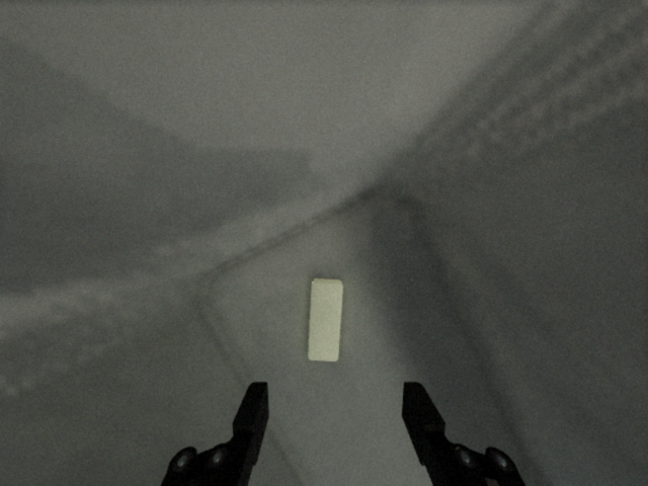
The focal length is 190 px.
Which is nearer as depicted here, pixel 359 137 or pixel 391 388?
pixel 359 137

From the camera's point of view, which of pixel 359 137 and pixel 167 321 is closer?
pixel 359 137

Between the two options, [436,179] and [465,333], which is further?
[465,333]

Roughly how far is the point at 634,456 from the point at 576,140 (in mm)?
167

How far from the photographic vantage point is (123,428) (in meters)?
0.108

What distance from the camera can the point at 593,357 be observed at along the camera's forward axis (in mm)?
95

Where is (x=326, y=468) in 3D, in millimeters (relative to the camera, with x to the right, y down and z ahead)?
(3, 247, 211)

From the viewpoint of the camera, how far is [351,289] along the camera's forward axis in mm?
192

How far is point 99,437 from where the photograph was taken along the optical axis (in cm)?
10.0

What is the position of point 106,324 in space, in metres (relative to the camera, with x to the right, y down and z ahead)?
(-0.129, 0.048, 0.114)

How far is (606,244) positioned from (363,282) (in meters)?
0.142

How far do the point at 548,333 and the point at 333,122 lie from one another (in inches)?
6.58

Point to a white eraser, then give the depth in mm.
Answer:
(331, 291), 180 mm

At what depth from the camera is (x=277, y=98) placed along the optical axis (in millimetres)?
33

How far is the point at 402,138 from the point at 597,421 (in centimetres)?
19.4

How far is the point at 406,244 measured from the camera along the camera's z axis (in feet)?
0.616

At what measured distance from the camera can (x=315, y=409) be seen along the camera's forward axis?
0.205 meters

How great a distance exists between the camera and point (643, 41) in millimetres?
45
